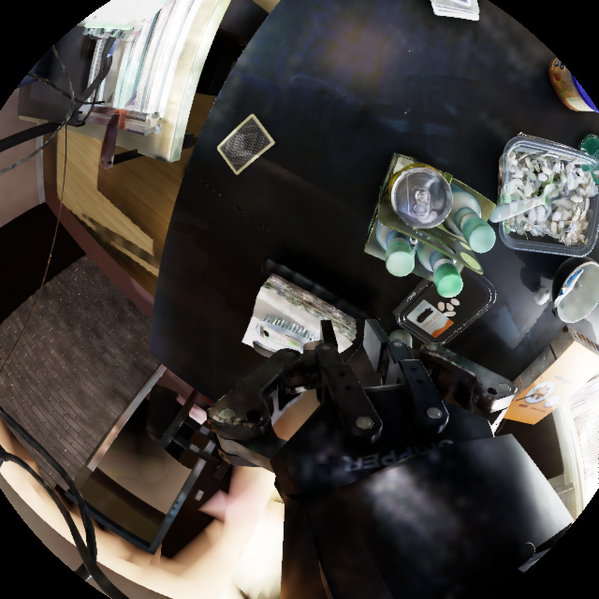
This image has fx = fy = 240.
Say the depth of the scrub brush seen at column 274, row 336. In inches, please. 15.5 in
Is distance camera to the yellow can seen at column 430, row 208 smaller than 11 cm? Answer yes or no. no
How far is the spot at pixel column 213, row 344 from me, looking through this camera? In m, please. 0.689 m
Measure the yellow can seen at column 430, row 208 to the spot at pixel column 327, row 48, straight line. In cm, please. 26.8 cm
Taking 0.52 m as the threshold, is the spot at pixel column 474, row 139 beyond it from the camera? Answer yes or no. no
